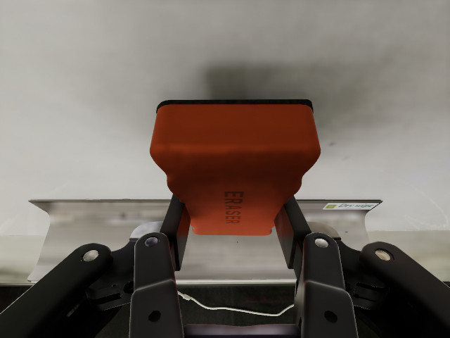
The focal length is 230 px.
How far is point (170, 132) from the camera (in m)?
0.07
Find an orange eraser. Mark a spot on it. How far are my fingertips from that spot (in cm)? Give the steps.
Where the fingertips would meet: pixel (232, 200), depth ~ 13.1 cm
Orange eraser: pixel (228, 144), depth ~ 7.1 cm
Forward = object depth - fingertip depth = 7.1 - 13.1 = -6.0 cm
Right of the fingertips ~ -0.3 cm
Down from the fingertips ~ -2.5 cm
Straight-line distance = sqrt(forward**2 + right**2 + down**2) = sqrt((-6.0)**2 + (-0.3)**2 + (-2.5)**2) = 6.5 cm
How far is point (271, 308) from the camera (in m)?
0.98
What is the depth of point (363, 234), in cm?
22.6
